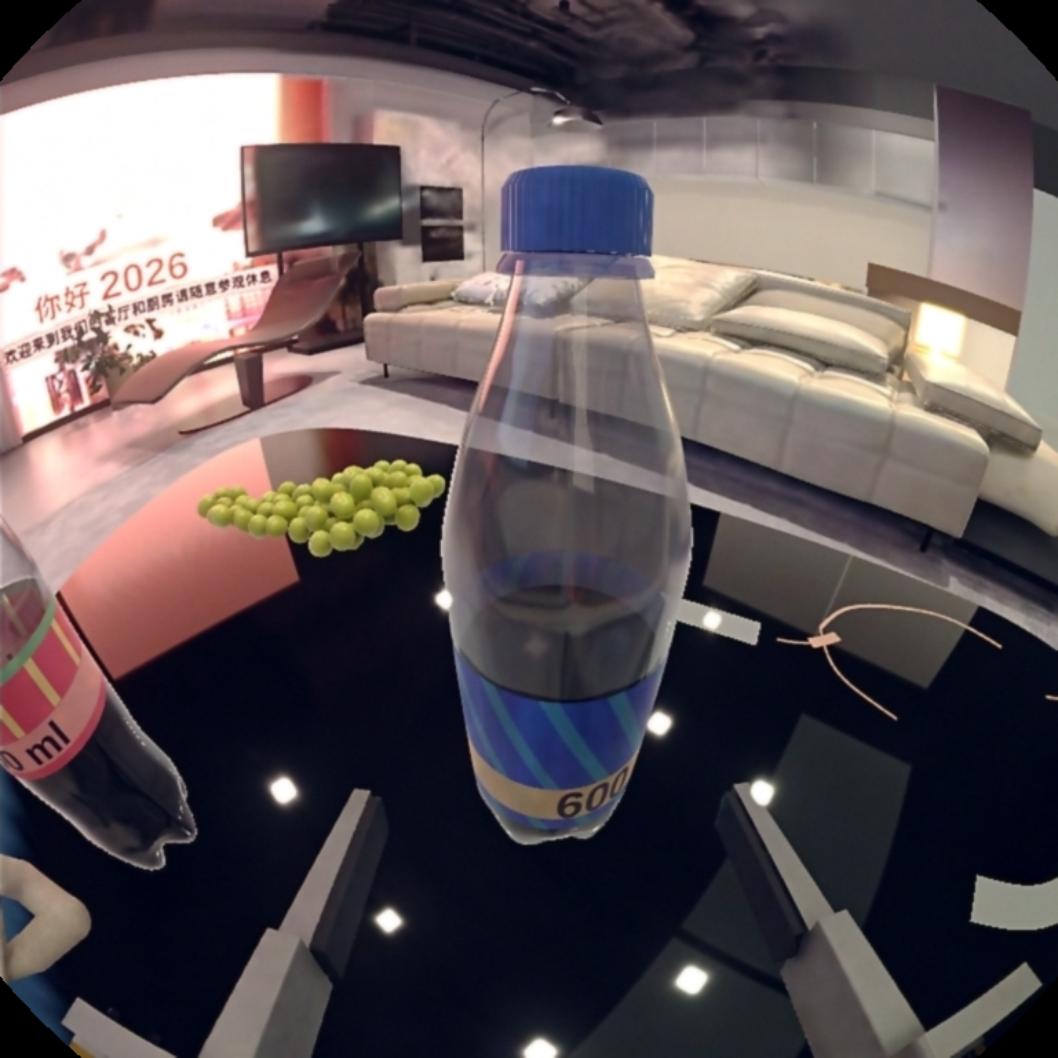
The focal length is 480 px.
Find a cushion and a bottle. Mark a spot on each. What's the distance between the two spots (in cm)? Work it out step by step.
Cushion: pixel (940, 380), depth ≈ 93.8 cm
Bottle: pixel (540, 524), depth ≈ 8.8 cm
Offset in the image plane ≈ 121.7 cm
Depth offset = 93.8 − 8.8 = 85.0 cm
Straight-line distance = √(offset in the image plane² + depth offset²) = √(121.7² + 85.0²) = 148.4 cm
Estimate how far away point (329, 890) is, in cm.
6.7
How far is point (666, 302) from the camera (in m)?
1.72
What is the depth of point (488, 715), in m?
0.12
